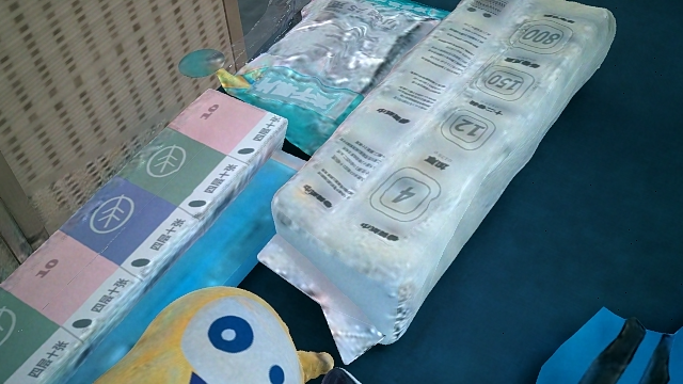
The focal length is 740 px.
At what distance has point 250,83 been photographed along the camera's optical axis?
2.052ft

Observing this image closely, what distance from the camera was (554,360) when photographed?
0.46 meters

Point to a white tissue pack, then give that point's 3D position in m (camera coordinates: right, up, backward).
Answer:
[354,242], at (0.008, -0.031, -0.452)

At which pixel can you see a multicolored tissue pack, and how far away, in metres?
[229, 131], 0.560 metres

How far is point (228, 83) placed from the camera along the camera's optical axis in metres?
0.63

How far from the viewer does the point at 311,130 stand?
0.59m

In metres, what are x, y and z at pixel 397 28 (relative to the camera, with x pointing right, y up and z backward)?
(0.050, 0.145, -0.656)

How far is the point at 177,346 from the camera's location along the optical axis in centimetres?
38.9

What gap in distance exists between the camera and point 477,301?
51.0cm

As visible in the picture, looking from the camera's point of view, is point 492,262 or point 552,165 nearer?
point 492,262

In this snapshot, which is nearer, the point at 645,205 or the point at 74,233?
the point at 74,233

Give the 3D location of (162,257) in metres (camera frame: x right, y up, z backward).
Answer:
(-0.119, -0.044, -0.492)

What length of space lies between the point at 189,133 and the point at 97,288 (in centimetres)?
14.1

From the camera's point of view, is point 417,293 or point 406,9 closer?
point 417,293

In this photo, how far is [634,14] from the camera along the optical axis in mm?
703

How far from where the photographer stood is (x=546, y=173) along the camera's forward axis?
581 mm

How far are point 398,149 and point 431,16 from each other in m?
0.24

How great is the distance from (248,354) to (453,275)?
18.6 cm

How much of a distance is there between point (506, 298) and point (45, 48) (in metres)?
0.66
